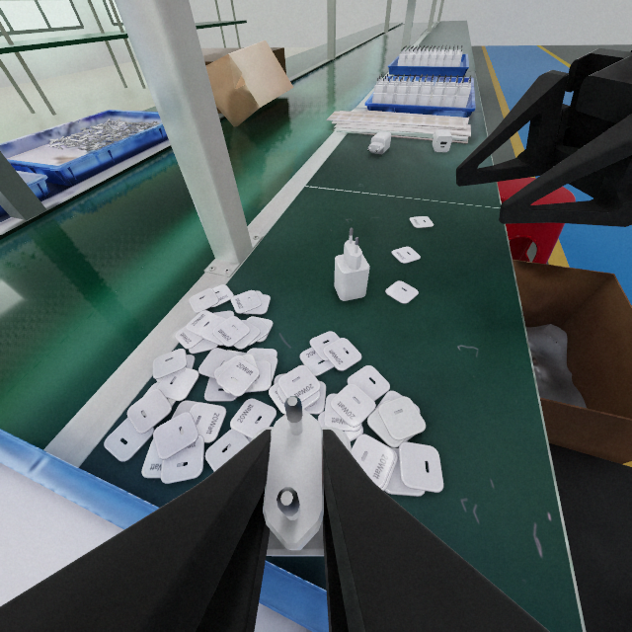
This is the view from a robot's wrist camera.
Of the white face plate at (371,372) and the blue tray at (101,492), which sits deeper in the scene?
the white face plate
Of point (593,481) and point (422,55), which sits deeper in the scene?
point (422,55)
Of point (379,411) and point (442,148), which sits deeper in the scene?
point (442,148)
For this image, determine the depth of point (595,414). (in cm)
56.5 centimeters
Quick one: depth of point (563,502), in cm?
60.3 centimeters
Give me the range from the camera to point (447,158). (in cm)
61.1 centimeters
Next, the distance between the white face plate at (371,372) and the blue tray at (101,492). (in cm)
21.9 centimeters
